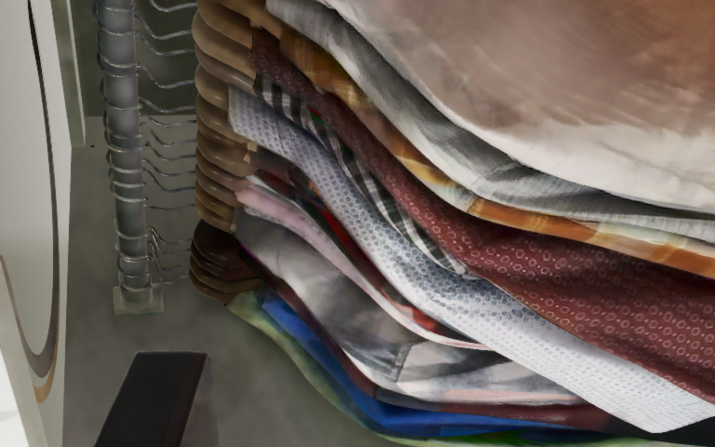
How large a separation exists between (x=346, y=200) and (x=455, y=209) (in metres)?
0.093

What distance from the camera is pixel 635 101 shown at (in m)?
0.436

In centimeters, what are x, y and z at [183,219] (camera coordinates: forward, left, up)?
(89.7, 19.8, 0.5)

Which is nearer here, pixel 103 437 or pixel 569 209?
pixel 103 437

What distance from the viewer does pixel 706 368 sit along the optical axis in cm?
50.6

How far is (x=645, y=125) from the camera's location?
435 mm

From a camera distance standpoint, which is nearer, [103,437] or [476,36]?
[103,437]

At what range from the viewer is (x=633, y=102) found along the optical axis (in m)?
0.436

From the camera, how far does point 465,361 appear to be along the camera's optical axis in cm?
61.3

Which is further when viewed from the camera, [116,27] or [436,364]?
[436,364]

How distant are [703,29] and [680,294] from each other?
165 mm

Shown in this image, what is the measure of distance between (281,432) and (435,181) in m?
0.348

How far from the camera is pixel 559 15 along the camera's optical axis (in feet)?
1.483

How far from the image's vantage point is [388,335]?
0.620 metres

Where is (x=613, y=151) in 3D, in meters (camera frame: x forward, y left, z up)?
(0.436, -0.143, 0.040)

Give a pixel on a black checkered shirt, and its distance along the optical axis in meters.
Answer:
(384, 202), 0.529 meters

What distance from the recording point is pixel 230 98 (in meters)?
0.593

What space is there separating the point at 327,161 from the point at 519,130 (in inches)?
6.82
